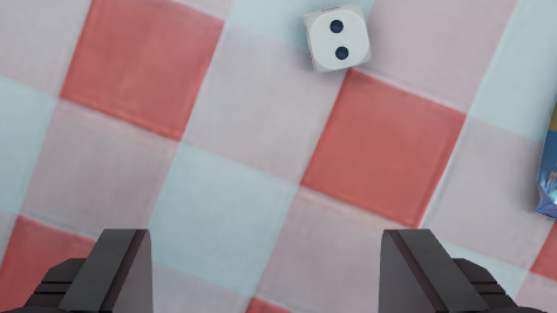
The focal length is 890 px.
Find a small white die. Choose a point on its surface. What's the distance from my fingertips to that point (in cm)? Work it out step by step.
Where the fingertips would meet: pixel (266, 301), depth: about 13.7 cm
Small white die: pixel (350, 35), depth: about 25.8 cm
Ahead = object depth - fingertip depth = 25.8 - 13.7 = 12.1 cm
Right of the fingertips: about 2.7 cm
Down from the fingertips: about -6.2 cm
Distance = sqrt(ahead^2 + right^2 + down^2) = sqrt(12.1^2 + 2.7^2 + (-6.2)^2) = 13.9 cm
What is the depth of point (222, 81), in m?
0.280
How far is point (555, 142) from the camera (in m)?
0.274
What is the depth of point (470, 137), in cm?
28.4
